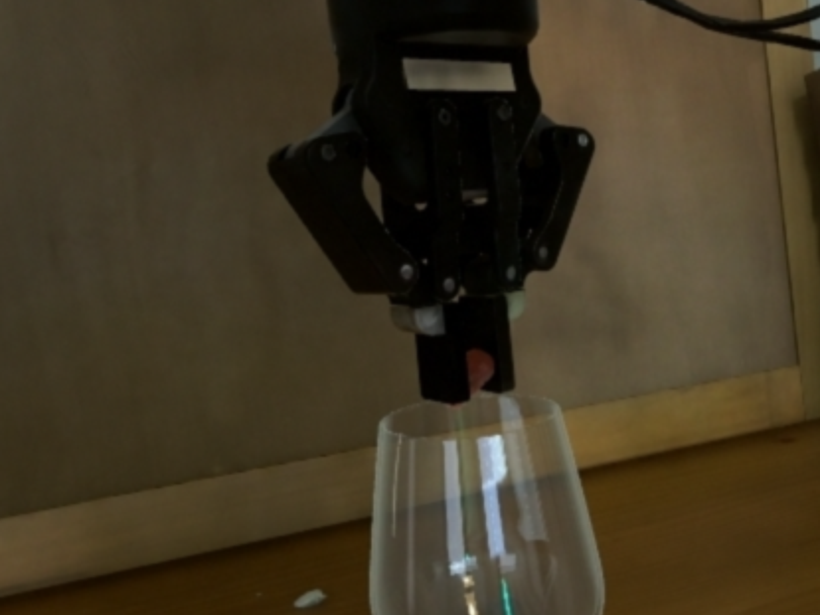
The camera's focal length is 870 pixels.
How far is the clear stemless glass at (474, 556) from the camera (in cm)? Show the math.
True size ≈ 8.3 cm
Endpoints: (369, 571), (594, 540)
Size in pixels = √((594 - 369)² + (571 - 540)²) = 227 px
Distance = focal length × true size / size in pixels = 870 × 8.3 / 227 = 31.8 cm
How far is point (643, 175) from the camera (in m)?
0.614
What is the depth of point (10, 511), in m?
0.484
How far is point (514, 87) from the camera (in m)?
0.317
